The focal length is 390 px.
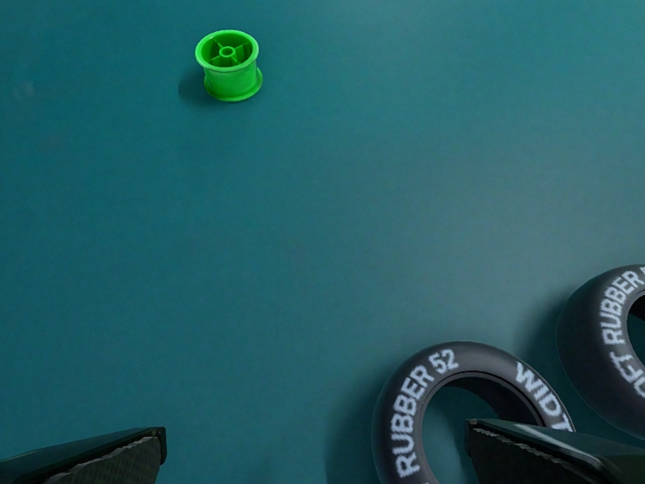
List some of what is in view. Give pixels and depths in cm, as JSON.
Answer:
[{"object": "green hub", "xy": [228, 71], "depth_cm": 15.8}, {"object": "black rubber tire", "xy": [507, 381], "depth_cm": 9.9}]

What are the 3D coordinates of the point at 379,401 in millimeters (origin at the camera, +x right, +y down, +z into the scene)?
(15, 42, 104)

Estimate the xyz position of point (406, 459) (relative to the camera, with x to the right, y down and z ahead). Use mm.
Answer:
(19, 50, 91)

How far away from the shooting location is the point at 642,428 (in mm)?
102

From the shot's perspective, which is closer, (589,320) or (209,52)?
(589,320)

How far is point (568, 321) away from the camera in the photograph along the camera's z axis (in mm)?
117

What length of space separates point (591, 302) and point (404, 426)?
6.5cm

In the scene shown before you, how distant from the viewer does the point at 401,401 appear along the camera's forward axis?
9.7 centimetres

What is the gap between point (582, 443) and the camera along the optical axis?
0.041 meters

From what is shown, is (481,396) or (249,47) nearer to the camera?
(481,396)

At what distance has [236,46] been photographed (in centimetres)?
17.5

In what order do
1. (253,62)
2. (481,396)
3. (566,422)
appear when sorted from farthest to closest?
(253,62)
(481,396)
(566,422)

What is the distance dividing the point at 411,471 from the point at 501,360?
36mm

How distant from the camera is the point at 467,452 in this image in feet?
0.206

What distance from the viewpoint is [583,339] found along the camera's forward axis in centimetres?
10.9

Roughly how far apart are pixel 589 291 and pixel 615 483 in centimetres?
9.9

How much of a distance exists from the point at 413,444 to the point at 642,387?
0.199 ft

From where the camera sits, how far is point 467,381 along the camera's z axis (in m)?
0.118
